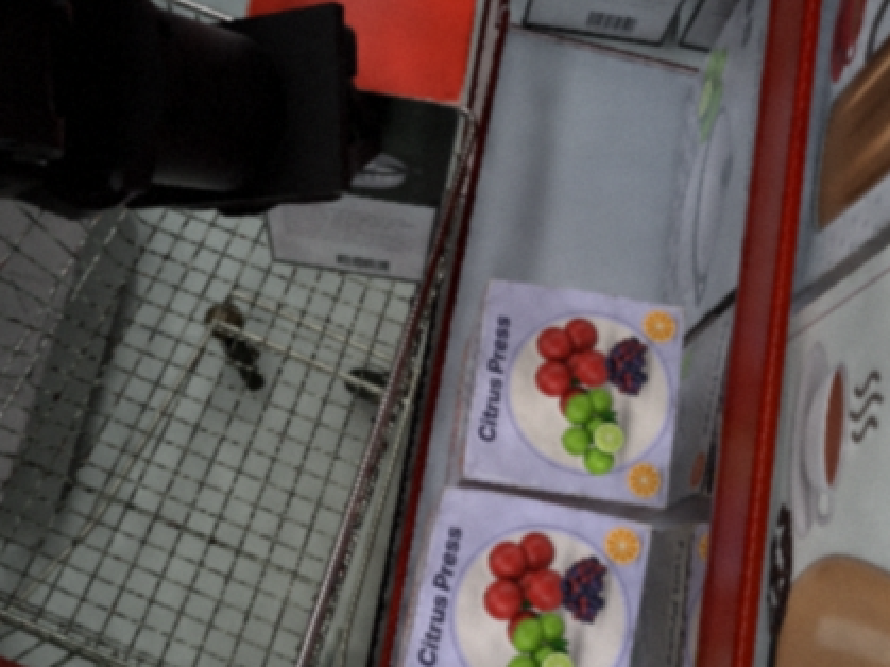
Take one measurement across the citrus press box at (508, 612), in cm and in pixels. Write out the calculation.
True size ≈ 11.6 cm
Edge pixels: (410, 592), (634, 638)
Size in the image = √((634 - 410)² + (638 - 592)²) = 229 px
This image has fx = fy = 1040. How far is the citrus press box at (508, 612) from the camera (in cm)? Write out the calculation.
Distance = focal length × true size / size in the image = 1040 × 11.6 / 229 = 52.7 cm
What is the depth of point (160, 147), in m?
0.325
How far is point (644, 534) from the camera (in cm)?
53.3
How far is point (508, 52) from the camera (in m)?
0.765
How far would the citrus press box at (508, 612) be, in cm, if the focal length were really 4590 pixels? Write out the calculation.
Distance = focal length × true size / size in the image = 4590 × 11.6 / 229 = 232.5 cm
